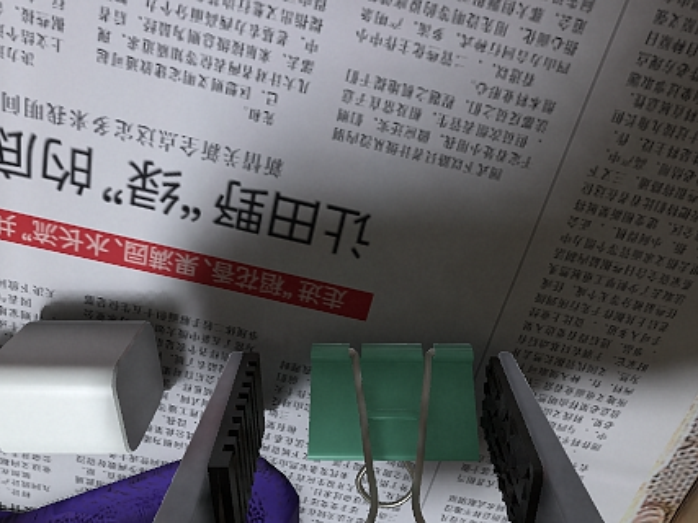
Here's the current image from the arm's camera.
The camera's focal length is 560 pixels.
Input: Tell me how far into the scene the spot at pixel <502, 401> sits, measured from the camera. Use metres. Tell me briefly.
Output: Approximately 0.127m.
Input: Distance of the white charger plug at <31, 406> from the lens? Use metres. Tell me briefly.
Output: About 0.124m.
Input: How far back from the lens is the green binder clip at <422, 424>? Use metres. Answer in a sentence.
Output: Its depth is about 0.133m.
